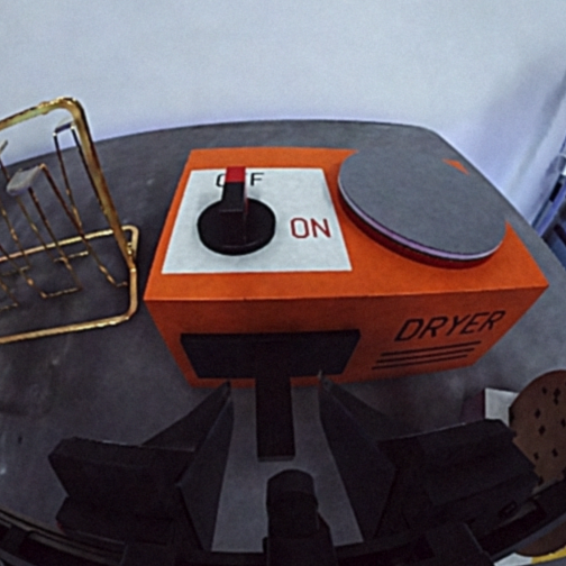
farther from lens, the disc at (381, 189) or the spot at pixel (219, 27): The spot at pixel (219, 27)
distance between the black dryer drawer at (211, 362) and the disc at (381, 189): 13.6 centimetres
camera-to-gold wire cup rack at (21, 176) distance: 13.6 centimetres
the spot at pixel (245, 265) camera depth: 14.2 centimetres
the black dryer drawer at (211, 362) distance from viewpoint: 16.5 centimetres
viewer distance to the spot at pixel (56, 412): 18.2 centimetres
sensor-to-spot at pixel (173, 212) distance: 16.6 centimetres
